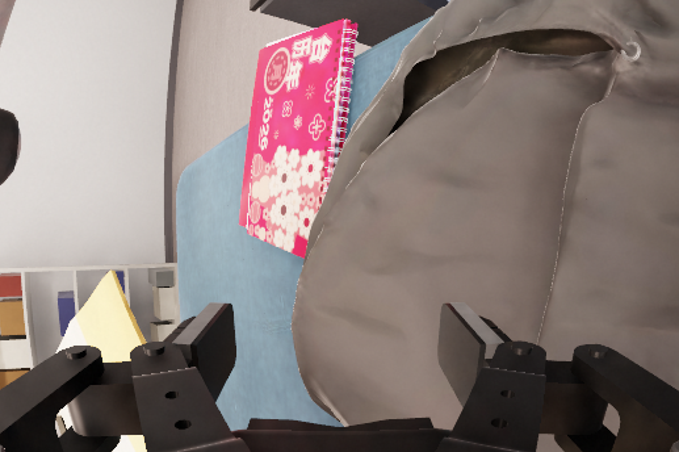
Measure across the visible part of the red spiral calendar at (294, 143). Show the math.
Physical size ~ 20.8 cm
Opposite edges: (281, 248), (310, 30)
Size in the image = sqrt((310 - 281)**2 + (248 - 30)**2) = 220 px
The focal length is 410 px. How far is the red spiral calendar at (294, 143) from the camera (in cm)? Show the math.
Depth = focal length * physical size / size in the image = 410 * 20.8 / 220 = 38.8 cm
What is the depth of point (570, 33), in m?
0.17
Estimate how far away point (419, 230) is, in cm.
21.8
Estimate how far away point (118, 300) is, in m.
0.22
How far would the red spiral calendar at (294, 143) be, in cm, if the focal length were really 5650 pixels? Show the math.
Depth = focal length * physical size / size in the image = 5650 * 20.8 / 220 = 534.2 cm
